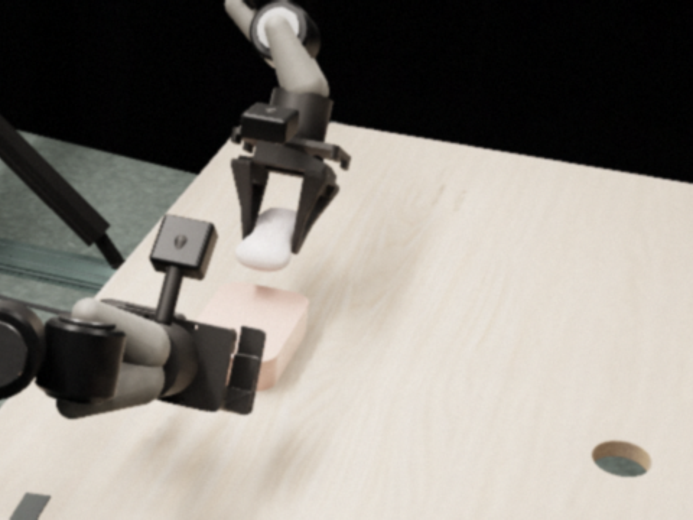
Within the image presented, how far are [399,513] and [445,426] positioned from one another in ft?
0.42

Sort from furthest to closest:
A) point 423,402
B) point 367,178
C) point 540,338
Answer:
point 367,178 > point 540,338 > point 423,402

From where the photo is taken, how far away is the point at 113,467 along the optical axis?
1.26 metres

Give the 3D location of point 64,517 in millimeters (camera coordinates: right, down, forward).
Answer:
(-218, 199, 1201)

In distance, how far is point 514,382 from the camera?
1398 mm

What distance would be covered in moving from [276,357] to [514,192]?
1.549 feet

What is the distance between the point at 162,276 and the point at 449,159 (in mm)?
418

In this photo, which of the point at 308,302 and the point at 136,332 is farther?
the point at 308,302

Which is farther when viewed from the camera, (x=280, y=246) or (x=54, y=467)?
(x=280, y=246)

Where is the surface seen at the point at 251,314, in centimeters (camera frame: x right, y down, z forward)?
(-8.6, 4.9, 141.0)

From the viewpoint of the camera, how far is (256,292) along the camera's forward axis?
1443 mm

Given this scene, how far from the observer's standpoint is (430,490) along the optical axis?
1256mm

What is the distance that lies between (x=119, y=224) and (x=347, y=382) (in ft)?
5.18

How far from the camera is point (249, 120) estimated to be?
1.35m

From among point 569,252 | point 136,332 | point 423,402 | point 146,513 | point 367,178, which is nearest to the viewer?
point 136,332

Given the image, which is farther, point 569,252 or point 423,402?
point 569,252

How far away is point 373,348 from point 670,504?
0.32 m

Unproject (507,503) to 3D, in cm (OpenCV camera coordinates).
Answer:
(12.9, 19.4, 124.7)

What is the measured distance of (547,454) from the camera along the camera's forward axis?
51.45 inches

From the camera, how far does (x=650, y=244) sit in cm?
163.6

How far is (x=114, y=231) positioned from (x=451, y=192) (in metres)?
1.28

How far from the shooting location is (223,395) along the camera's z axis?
1191 mm

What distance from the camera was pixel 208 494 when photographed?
4.054 feet
